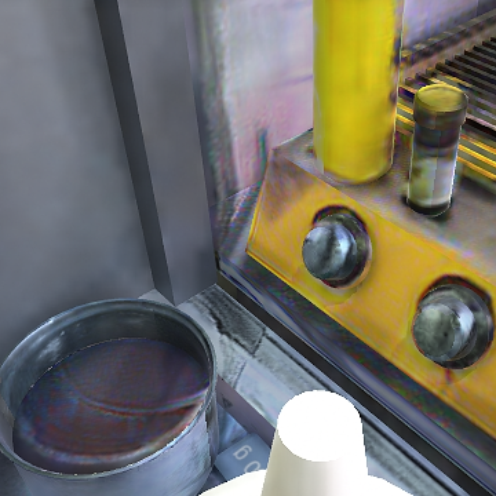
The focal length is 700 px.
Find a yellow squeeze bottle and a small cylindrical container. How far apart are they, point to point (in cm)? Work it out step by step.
Yellow squeeze bottle: at (367, 91), depth: about 49.7 cm
Small cylindrical container: at (445, 123), depth: about 46.4 cm
Difference in the image plane: about 5.7 cm
Depth difference = 49.7 - 46.4 = 3.3 cm
Distance = sqrt(difference in the image plane^2 + depth difference^2) = sqrt(5.7^2 + 3.3^2) = 6.6 cm
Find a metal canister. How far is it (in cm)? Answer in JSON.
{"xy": [137, 416], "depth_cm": 55.8}
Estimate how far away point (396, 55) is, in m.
0.493
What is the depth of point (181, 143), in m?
0.573
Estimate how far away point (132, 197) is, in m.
0.611
